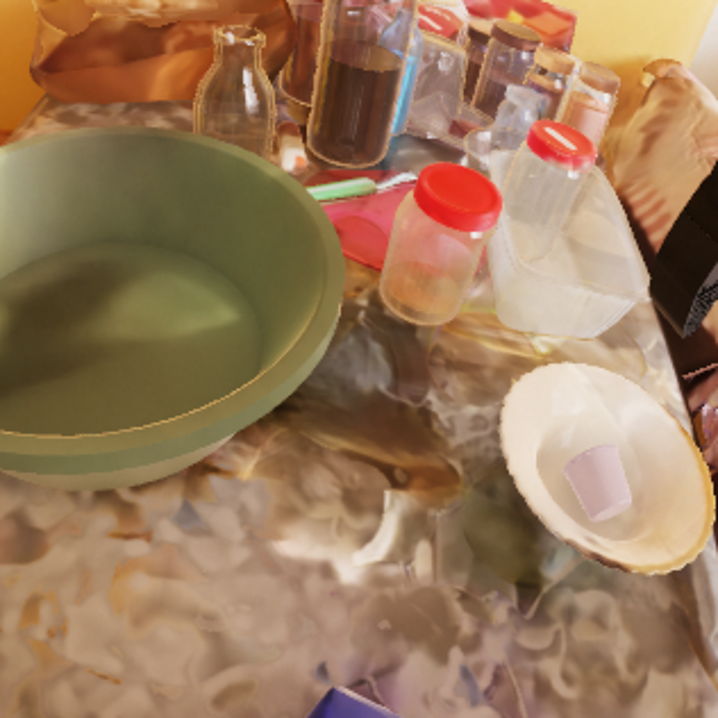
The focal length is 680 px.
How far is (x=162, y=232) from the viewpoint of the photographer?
0.494 meters

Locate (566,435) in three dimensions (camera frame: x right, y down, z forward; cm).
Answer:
(14.2, 4.7, 44.9)

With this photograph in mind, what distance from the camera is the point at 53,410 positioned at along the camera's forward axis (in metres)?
0.381

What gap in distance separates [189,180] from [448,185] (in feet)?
0.595

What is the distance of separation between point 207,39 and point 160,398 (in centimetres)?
45.2

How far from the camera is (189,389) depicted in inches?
16.24

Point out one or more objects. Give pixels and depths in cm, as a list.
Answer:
- brown bag (67, 62): 63.5 cm
- green basin (144, 330): 43.9 cm
- white bowl (537, 430): 41.8 cm
- bottle (353, 119): 59.2 cm

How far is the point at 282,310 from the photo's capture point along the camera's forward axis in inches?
17.02

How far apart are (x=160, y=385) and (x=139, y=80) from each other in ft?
1.318

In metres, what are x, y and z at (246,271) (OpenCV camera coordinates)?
(-0.077, -0.062, 0.474)

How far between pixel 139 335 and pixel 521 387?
0.814 feet

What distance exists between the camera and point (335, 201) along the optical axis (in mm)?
590

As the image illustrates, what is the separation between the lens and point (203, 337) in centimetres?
44.4

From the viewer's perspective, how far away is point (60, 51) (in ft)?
2.060

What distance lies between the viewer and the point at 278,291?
0.444m
